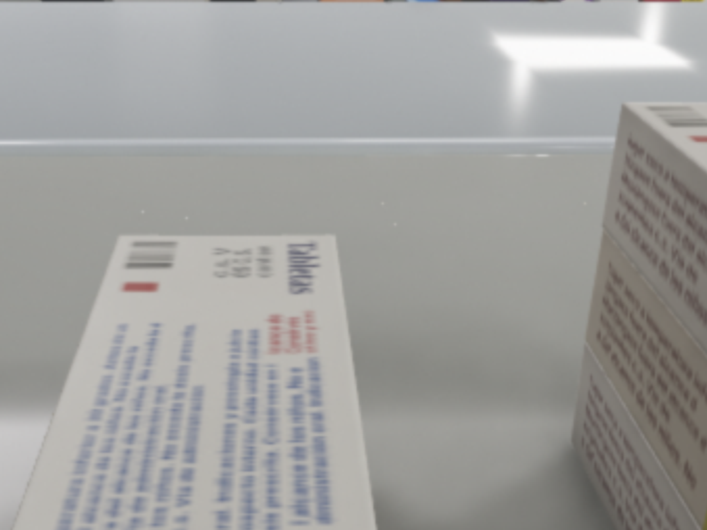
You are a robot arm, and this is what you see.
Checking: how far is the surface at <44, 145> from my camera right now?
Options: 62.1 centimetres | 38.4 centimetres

38.4 centimetres

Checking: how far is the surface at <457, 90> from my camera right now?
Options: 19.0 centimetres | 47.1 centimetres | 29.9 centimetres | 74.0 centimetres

47.1 centimetres

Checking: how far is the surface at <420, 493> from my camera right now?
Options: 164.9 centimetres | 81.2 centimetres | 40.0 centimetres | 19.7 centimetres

19.7 centimetres

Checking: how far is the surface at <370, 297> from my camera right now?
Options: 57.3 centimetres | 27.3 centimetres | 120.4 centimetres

27.3 centimetres

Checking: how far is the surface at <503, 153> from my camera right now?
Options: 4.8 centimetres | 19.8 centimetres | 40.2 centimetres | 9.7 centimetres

40.2 centimetres

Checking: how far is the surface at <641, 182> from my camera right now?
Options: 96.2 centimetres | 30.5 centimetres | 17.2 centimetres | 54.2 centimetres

17.2 centimetres

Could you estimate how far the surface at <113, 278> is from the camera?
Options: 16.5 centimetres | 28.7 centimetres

16.5 centimetres

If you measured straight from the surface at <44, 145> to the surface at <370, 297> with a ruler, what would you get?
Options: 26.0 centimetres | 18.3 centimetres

18.3 centimetres

